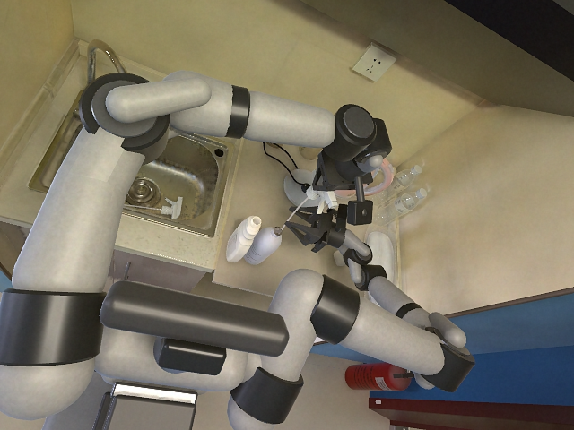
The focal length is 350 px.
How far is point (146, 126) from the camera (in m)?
0.368
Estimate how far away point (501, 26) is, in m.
0.524
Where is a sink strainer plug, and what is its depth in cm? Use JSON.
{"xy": [137, 190], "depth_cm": 118.6}
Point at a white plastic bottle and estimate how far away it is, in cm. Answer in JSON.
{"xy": [238, 246], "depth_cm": 92.3}
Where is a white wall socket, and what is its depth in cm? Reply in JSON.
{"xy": [377, 55], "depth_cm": 98.0}
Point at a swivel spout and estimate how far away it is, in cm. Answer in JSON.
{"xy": [113, 55], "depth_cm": 76.4}
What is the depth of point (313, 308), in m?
0.491
